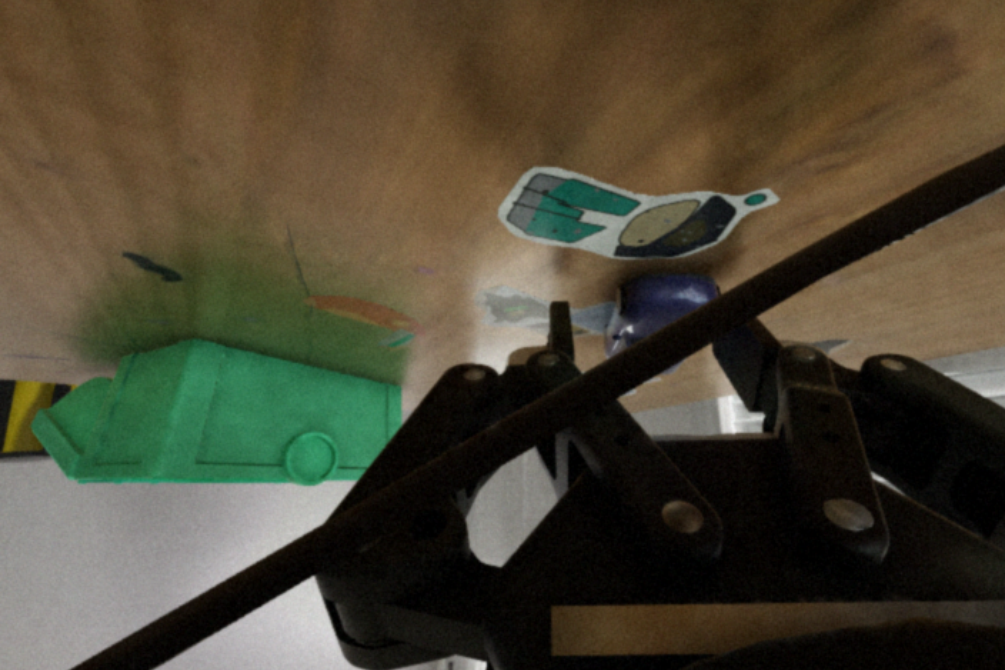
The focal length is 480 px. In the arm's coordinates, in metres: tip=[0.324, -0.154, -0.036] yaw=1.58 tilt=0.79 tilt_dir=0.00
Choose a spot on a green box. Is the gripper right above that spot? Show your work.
Green box: at (136, 413)
Spot straight below the gripper: (639, 308)
Gap right in the picture: about -0.223 m
Gap up in the picture: about -0.058 m
Picture right, in the arm's axes = (cos(yaw), sin(yaw)) = (cos(1.58), sin(1.58)) = (-0.009, 1.000)
Picture up, in the arm's axes = (-sin(yaw), cos(yaw)) = (-1.000, -0.009)
Move = gap right * picture right + gap up * picture up = -0.223 * (-0.009, 1.000) + (-0.058) * (-1.000, -0.009) = (0.060, -0.222) m
New position = tip + move = (0.324, -0.154) + (0.060, -0.222) = (0.384, -0.376) m
Distance to move = sqrt(0.060^2 + (-0.222)^2) = 0.230 m
Lined up (within 0.02 m)? 0.230 >= 0.02, so no
